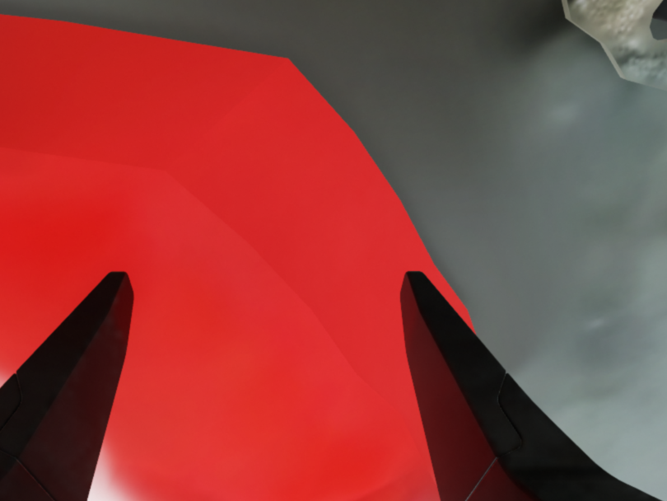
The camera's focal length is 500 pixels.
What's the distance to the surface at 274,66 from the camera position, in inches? About 6.4 inches.
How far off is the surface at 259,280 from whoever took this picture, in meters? About 0.155 meters.
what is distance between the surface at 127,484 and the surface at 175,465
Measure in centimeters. About 1.9 centimeters.
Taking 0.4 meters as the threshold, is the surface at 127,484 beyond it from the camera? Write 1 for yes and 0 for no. 0
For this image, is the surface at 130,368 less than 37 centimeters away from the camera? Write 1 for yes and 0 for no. 1
